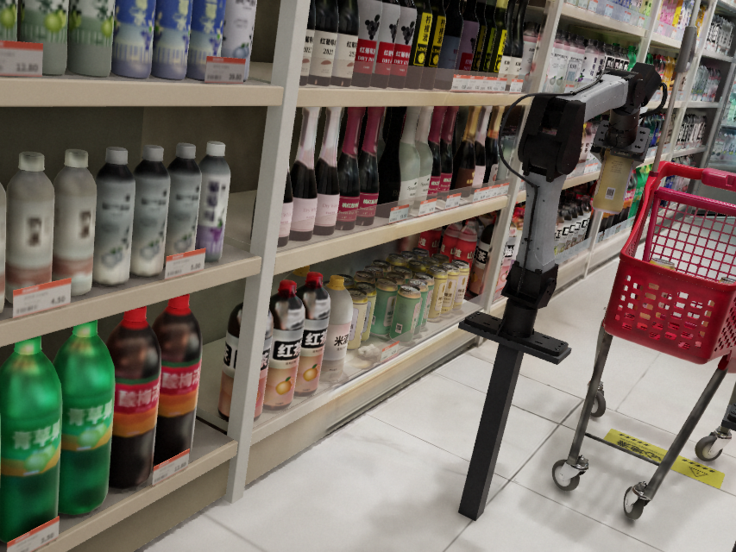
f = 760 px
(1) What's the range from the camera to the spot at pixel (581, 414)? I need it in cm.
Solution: 180 centimeters
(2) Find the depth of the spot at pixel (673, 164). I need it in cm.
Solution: 202 centimeters
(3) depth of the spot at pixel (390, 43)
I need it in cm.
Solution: 156 centimeters
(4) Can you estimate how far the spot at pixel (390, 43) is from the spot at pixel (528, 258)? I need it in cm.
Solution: 52 centimeters
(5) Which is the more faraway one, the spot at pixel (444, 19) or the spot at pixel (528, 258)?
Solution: The spot at pixel (444, 19)
